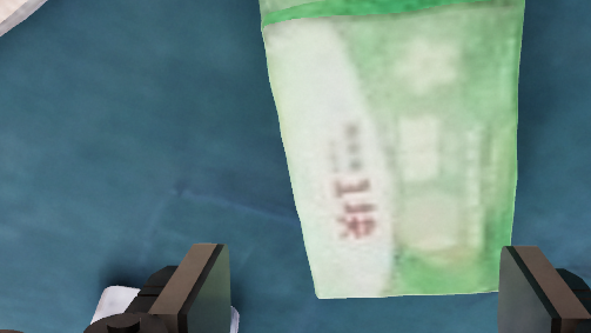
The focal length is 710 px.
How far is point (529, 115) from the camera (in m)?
0.244
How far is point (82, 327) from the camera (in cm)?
32.7
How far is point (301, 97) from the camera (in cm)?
19.3
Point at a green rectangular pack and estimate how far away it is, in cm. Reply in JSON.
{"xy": [401, 80], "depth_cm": 18.8}
